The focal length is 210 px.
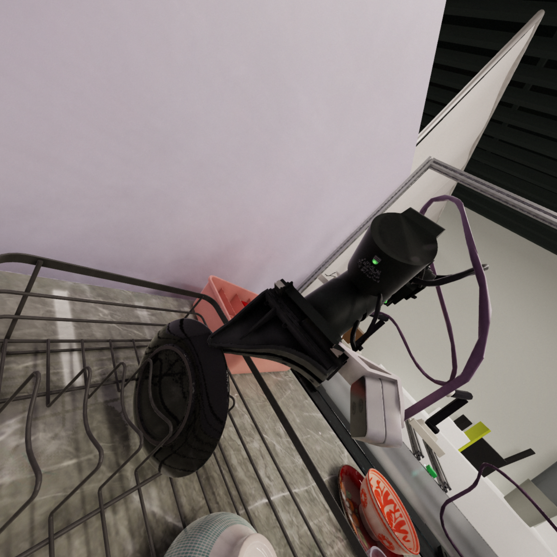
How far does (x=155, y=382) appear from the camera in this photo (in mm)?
223

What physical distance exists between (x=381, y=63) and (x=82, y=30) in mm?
527

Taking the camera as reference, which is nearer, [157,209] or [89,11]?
[89,11]

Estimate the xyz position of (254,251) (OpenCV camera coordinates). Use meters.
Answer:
(-0.075, -0.084, 0.647)

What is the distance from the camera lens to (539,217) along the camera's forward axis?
0.738 metres

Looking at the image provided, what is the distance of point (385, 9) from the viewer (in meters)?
0.378

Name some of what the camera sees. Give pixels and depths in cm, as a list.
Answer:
- black wire dish rack [50,540]: 14.2 cm

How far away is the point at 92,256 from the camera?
14.95 inches

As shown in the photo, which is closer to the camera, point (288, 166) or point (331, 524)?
point (331, 524)

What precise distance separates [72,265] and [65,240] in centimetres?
18.8

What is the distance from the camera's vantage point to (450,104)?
0.831 m

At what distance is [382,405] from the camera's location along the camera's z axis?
5.89 inches

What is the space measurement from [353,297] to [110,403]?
308 millimetres

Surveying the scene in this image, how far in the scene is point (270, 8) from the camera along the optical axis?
0.284 metres

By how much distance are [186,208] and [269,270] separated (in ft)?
1.351

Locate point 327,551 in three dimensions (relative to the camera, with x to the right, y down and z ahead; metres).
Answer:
(0.071, 0.400, 0.304)

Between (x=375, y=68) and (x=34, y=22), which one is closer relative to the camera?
(x=34, y=22)

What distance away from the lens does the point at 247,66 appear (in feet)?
1.027
